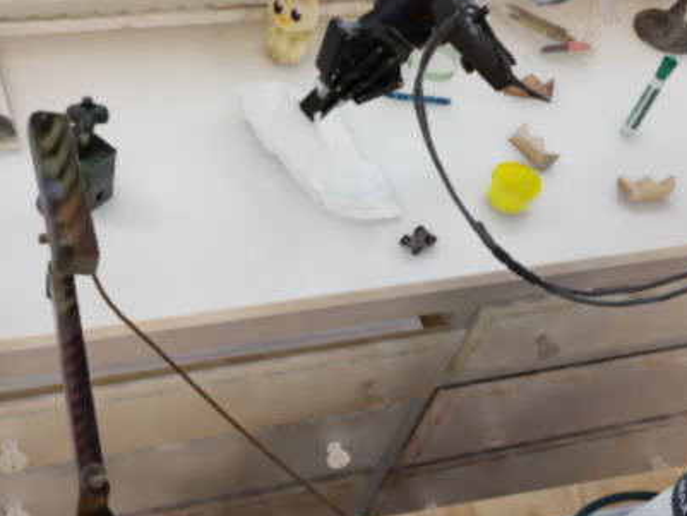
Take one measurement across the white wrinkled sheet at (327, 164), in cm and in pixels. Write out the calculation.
Actual span ≈ 19.1 cm
Edges: (265, 82), (369, 220)
Span in the image = √((369 - 265)² + (220 - 82)²) = 173 px
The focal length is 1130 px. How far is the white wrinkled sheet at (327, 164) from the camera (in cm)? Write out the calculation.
Depth = focal length × actual span / span in the image = 1130 × 19.1 / 173 = 124.8 cm
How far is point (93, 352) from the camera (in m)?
1.211
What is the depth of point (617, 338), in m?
1.519
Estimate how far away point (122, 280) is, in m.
1.175
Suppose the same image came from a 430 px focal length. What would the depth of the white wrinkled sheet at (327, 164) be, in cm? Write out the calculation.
Depth = focal length × actual span / span in the image = 430 × 19.1 / 173 = 47.5 cm
